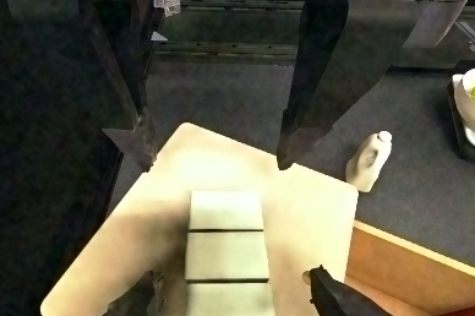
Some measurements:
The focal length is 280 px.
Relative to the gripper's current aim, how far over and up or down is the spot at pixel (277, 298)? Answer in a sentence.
Move the gripper 24 millimeters to the right and 38 millimeters down.
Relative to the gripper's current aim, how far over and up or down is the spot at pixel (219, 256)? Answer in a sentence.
Move the gripper 7 millimeters to the left and 0 millimeters up.
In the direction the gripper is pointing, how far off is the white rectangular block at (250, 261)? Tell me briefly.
9 millimeters more.
